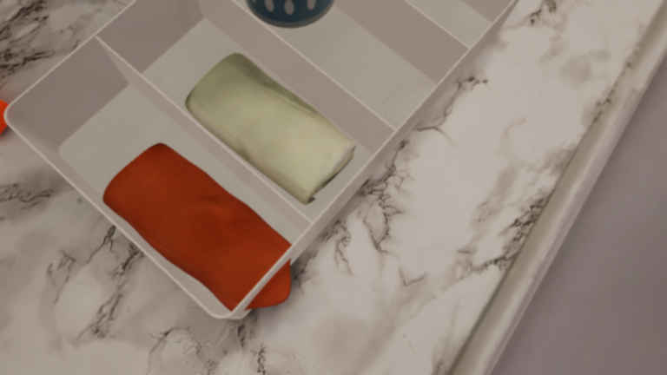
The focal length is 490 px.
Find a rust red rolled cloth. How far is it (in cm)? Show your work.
Pixel: (155, 179)
Opposite edges: (165, 257), (222, 186)
Size in pixels = √((222 − 165)² + (257 − 186)²) = 91 px
Physical size ≈ 5.1 cm
Depth = focal length × physical size / size in pixels = 490 × 5.1 / 91 = 27.5 cm
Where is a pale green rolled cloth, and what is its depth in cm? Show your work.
Pixel: (303, 164)
Opposite edges: (205, 74), (334, 177)
Size in pixels = √((334 − 205)² + (177 − 74)²) = 165 px
Physical size ≈ 10.4 cm
Depth = focal length × physical size / size in pixels = 490 × 10.4 / 165 = 30.9 cm
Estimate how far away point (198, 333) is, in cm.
29.9
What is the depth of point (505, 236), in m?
0.325
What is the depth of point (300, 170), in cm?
29.4
